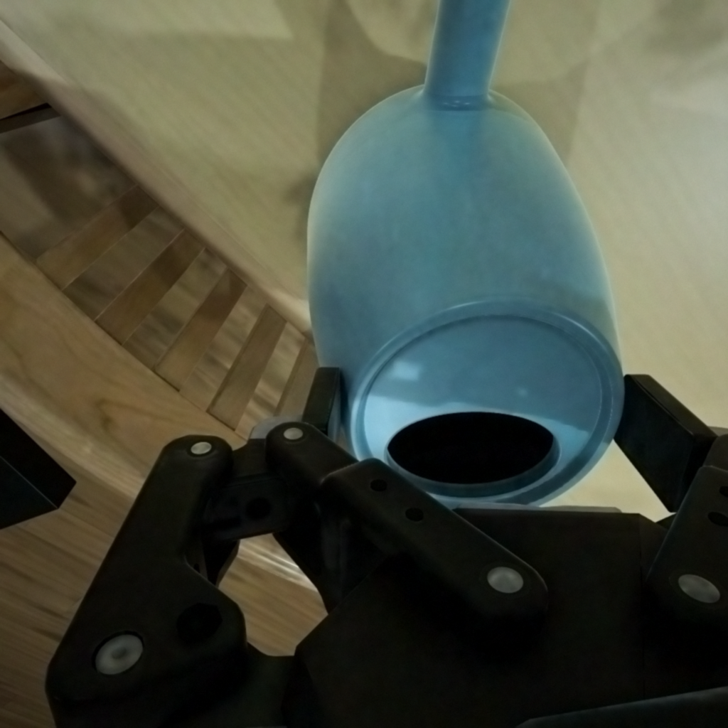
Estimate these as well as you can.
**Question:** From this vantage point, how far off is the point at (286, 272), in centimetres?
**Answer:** 34.5 cm

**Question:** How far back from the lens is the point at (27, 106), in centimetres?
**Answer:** 35.9 cm

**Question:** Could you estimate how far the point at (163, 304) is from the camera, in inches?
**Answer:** 47.4 in

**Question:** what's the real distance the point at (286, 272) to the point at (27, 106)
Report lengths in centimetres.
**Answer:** 21.1 cm

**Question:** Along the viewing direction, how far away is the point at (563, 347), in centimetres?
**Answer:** 13.7 cm

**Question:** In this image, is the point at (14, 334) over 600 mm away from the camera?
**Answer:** No

